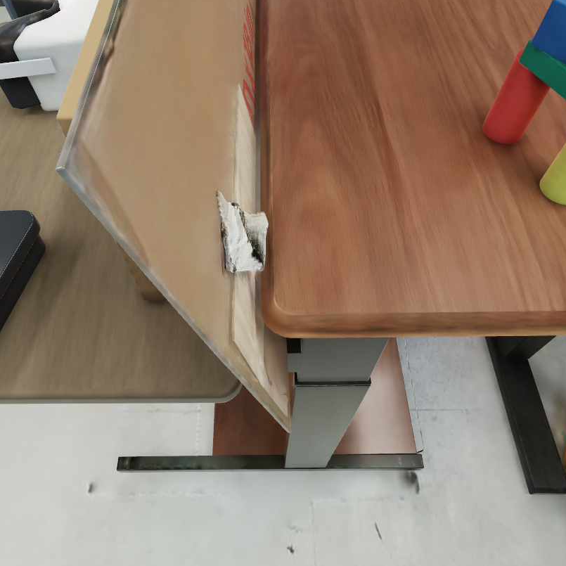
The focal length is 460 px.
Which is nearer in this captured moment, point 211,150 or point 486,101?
point 211,150

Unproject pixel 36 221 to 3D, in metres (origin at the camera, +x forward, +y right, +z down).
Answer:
(0.434, -0.242, -0.060)

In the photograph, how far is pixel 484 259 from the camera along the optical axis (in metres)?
0.30

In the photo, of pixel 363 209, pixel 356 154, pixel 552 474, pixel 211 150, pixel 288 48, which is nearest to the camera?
pixel 211 150

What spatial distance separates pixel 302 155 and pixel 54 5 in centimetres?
42.6

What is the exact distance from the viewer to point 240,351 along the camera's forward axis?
9.94 inches

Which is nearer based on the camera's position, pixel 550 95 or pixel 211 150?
pixel 211 150

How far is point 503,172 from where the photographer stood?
0.34 metres

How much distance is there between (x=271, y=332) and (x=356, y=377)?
156 mm

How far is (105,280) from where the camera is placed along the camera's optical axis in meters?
0.45

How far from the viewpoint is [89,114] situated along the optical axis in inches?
5.30

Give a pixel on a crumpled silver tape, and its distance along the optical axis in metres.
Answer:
(235,233), 0.265 metres

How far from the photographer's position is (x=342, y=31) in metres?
0.43

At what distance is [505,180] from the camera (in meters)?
0.34

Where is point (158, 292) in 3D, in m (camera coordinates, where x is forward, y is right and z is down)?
(0.422, -0.117, 0.008)

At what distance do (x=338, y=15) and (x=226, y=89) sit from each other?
8.31 inches

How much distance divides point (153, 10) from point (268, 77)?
0.713ft

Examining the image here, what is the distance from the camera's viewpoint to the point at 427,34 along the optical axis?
1.421ft
